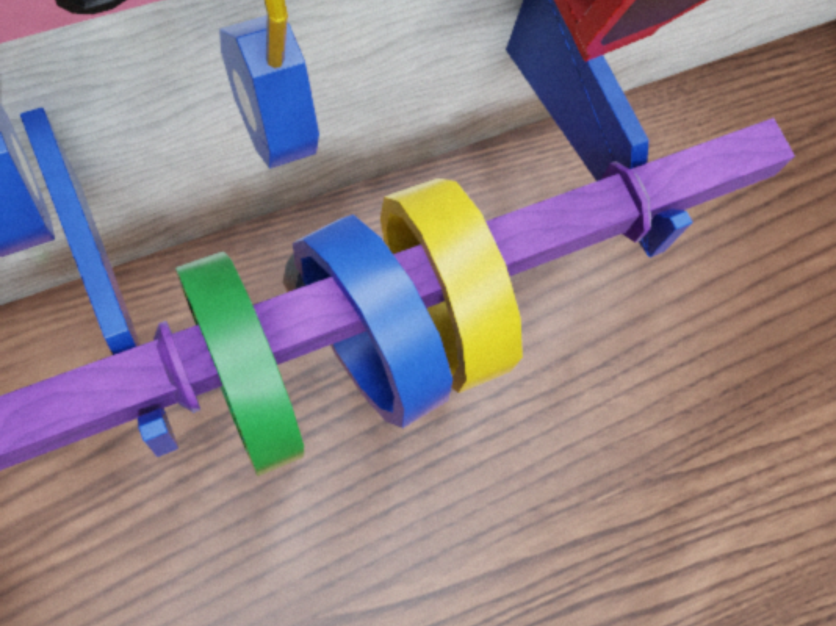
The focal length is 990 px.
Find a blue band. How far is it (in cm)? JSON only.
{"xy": [401, 370], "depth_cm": 26.1}
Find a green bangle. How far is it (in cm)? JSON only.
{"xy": [268, 409], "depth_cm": 25.1}
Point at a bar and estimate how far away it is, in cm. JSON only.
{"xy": [531, 244], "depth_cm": 27.7}
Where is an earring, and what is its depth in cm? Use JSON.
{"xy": [266, 49], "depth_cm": 17.0}
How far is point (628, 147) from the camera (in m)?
0.294
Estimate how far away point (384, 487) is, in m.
0.367
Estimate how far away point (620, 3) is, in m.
0.221
